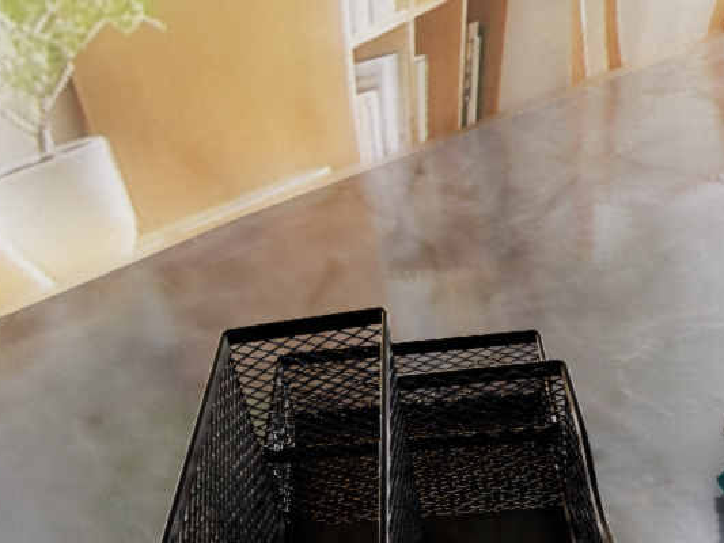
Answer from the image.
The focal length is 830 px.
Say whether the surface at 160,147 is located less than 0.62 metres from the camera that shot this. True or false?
true

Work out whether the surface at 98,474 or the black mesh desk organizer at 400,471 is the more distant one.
The farther one is the surface at 98,474.

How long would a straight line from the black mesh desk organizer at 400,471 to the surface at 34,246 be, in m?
Approximately 0.308 metres.

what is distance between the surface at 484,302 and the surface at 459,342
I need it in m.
About 0.089 metres apart.

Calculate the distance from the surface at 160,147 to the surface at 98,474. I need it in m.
They're about 0.204 metres apart.

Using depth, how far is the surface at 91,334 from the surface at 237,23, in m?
I get 0.184 metres.

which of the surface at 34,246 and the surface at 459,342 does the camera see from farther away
I think the surface at 34,246.

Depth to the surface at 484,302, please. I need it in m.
Roughly 0.402 metres.

